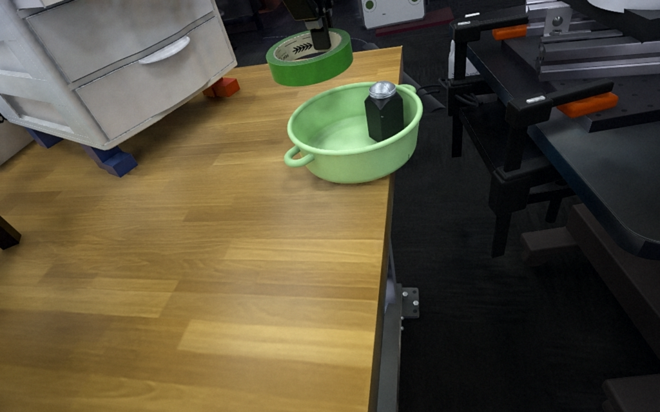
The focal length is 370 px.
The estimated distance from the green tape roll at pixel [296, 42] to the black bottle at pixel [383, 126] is 15.0 centimeters.
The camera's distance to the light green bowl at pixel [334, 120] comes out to 50.2 centimeters.
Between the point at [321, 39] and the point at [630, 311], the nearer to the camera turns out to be the point at [321, 39].
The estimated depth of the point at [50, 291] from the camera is 38.6 centimeters.
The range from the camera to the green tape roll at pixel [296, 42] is 45.3 centimeters.
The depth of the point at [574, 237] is 102.0 centimeters.
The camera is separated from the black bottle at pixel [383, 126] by 43.4 centimeters.
